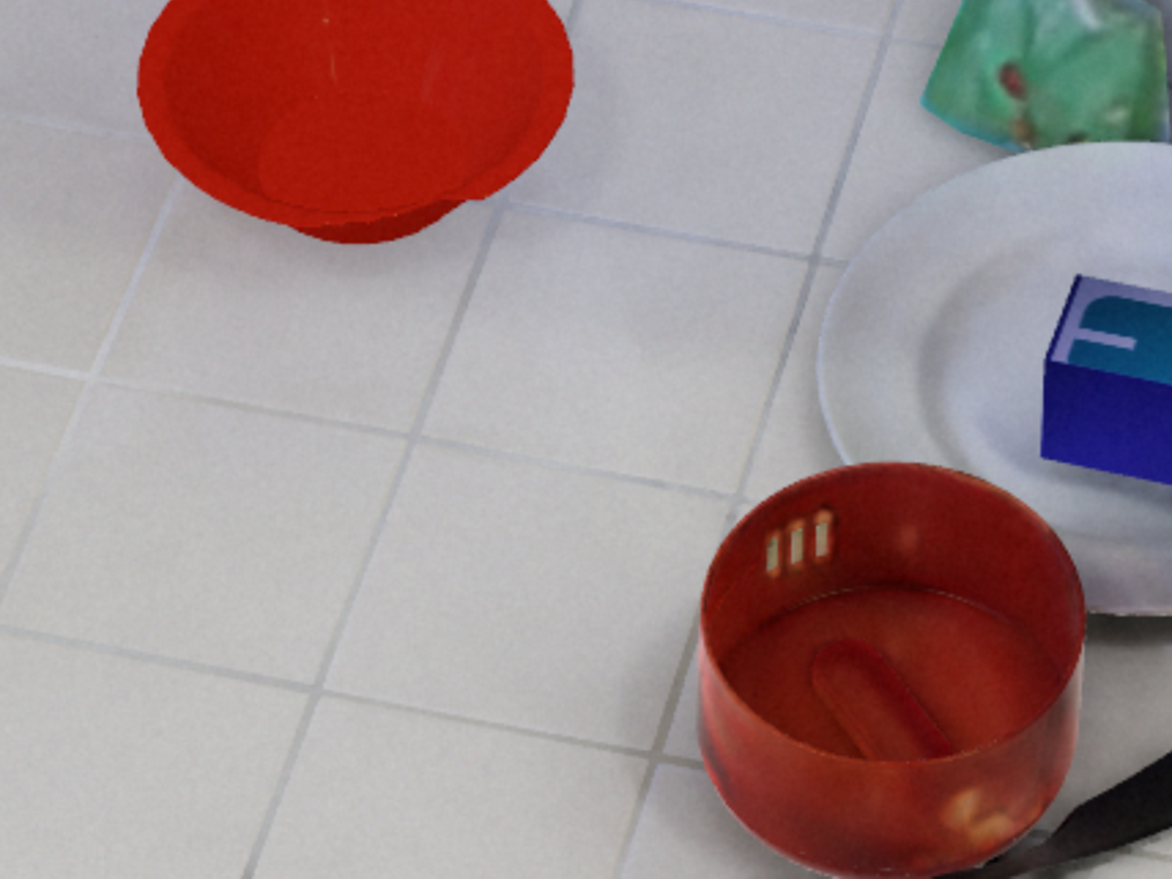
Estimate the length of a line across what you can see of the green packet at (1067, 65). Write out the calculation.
Real size ≈ 8.3 cm
Edges: (953, 19), (1168, 106)
Size in pixels = √((1168 - 953)² + (106 - 19)²) = 232 px
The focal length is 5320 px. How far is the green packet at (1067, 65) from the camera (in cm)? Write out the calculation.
Distance from the camera = focal length · real size / size in pixels = 5320 · 8.3 / 232 = 190.3 cm
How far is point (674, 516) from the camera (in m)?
1.751
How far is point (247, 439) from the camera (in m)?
1.778
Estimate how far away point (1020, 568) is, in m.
1.673
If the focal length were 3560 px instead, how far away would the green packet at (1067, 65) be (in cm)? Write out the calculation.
Distance from the camera = focal length · real size / size in pixels = 3560 · 8.3 / 232 = 127.4 cm
